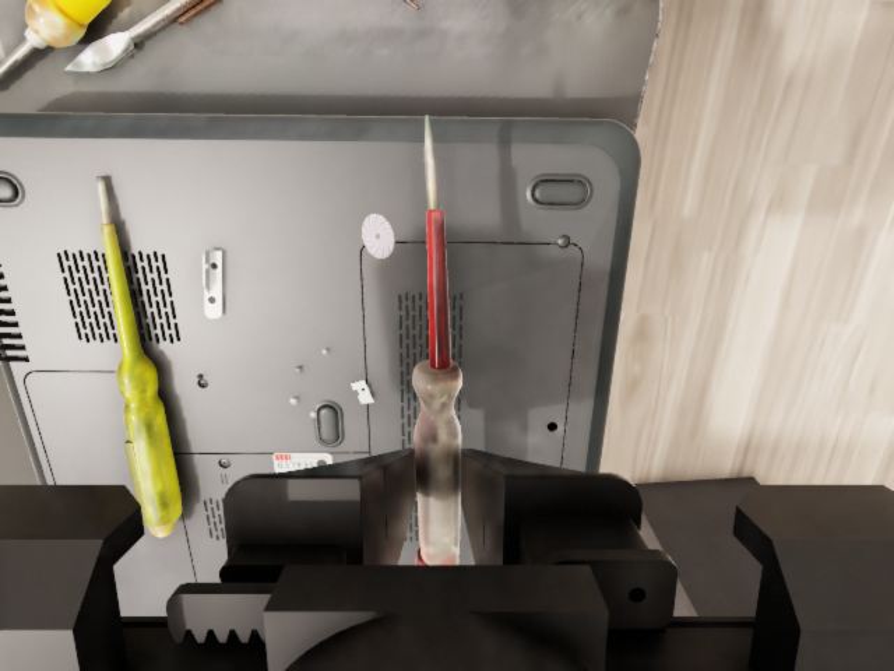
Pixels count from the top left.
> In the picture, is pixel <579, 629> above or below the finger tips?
Below.
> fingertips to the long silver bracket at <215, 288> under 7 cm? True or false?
False.
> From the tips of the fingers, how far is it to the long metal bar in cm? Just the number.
19.4
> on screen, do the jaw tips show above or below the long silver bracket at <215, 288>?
Below.
